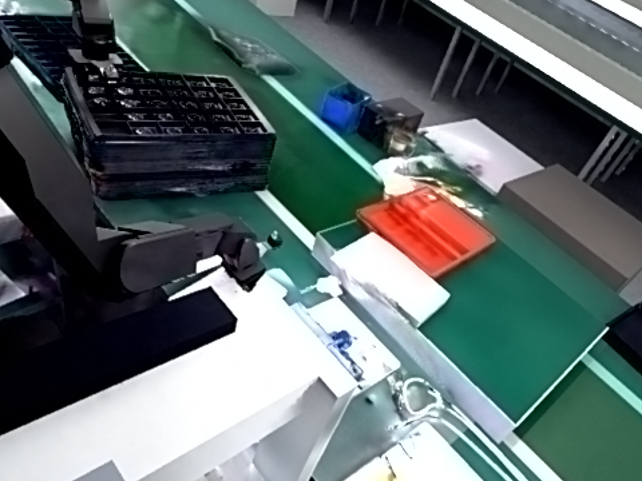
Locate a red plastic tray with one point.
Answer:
[444, 229]

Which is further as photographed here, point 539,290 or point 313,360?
point 539,290

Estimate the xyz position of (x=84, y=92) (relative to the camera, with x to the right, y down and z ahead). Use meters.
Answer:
(-0.558, -0.346, 1.320)

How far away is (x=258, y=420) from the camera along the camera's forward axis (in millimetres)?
588

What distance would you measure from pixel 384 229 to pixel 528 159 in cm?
126.2

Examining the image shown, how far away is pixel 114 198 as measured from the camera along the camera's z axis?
1.36 metres

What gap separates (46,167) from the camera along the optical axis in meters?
0.64

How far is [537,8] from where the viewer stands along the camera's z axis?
1.948 feet

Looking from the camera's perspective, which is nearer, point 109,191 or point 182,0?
point 109,191

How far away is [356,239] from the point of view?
53.10 inches

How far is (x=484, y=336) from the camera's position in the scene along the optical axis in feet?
3.85

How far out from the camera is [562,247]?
69.83 inches

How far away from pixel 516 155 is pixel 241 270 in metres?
1.71

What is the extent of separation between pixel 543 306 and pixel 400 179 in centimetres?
71.6

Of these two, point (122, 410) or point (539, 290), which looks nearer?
point (122, 410)

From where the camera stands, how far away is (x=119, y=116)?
133.5cm

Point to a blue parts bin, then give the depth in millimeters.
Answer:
[348, 110], 1947 millimeters

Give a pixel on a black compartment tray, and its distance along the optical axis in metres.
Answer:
(96, 120), 1.271 metres

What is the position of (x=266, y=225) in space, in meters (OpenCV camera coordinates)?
(-0.139, -0.032, 1.442)

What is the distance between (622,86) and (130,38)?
79.42 inches
